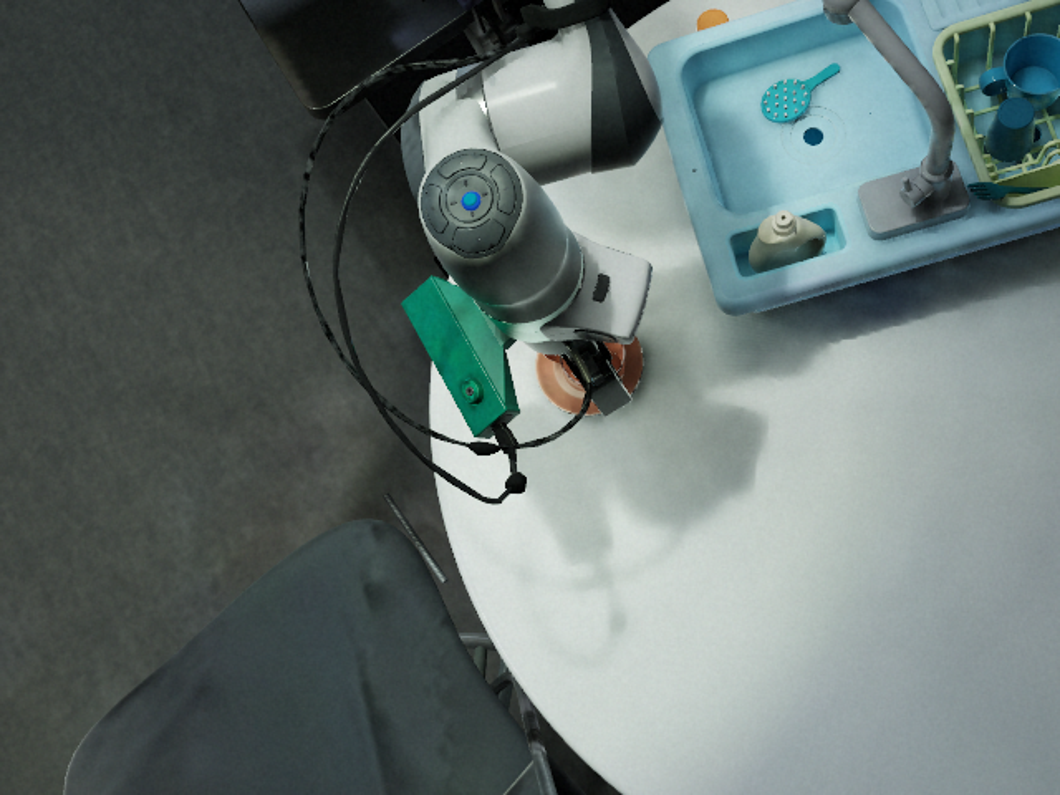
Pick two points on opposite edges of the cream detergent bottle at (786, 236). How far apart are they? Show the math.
Physical size ≈ 6.1 cm
Edge pixels: (750, 247), (821, 227)
Size in pixels = √((821 − 750)² + (247 − 227)²) = 74 px
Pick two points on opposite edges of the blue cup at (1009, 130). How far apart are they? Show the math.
Physical size ≈ 3.9 cm
Edge pixels: (987, 130), (1033, 130)
Size in pixels = 1033 − 987 = 46 px
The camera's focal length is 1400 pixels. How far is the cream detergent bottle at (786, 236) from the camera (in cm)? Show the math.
Depth = focal length × physical size ÷ size in pixels = 1400 × 6.1 ÷ 74 = 115.4 cm
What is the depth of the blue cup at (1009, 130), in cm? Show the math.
Depth = focal length × physical size ÷ size in pixels = 1400 × 3.9 ÷ 46 = 118.7 cm
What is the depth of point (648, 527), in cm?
123.6
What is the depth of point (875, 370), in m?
1.24
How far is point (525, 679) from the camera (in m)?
1.22
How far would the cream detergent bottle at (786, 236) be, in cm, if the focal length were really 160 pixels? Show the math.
Depth = focal length × physical size ÷ size in pixels = 160 × 6.1 ÷ 74 = 13.2 cm
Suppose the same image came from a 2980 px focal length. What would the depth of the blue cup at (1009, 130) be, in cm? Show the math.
Depth = focal length × physical size ÷ size in pixels = 2980 × 3.9 ÷ 46 = 252.7 cm
